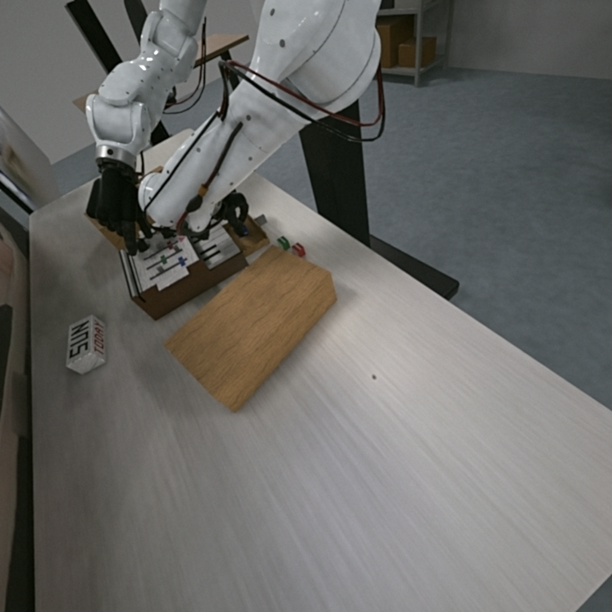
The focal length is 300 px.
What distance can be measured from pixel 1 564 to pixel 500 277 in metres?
1.694

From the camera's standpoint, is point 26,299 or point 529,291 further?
point 529,291

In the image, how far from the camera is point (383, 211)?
1.833 meters

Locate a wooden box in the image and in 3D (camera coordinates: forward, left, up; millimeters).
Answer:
(258, 334), at (466, 74, -45)

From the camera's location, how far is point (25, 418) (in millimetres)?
613

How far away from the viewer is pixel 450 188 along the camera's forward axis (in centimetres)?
181.8

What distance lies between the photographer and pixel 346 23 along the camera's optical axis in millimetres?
291

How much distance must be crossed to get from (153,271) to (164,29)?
0.577 meters

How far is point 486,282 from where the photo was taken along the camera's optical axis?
1376 millimetres

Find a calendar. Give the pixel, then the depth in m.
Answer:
[88,354], 0.584 m

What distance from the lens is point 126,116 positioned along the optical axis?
569 mm

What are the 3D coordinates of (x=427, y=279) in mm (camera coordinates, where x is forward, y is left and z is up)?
(1290, -518, 114)

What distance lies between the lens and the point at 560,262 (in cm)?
135.0

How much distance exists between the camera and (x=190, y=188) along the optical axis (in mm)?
423

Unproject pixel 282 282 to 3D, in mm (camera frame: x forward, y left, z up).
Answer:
(521, 40, 40)

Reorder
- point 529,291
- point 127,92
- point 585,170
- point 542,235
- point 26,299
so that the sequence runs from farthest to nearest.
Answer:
point 585,170 > point 542,235 > point 529,291 > point 26,299 > point 127,92

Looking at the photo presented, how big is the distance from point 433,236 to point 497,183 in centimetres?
56.7

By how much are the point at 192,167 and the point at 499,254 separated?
1.508 m

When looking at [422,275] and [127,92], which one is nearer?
[127,92]
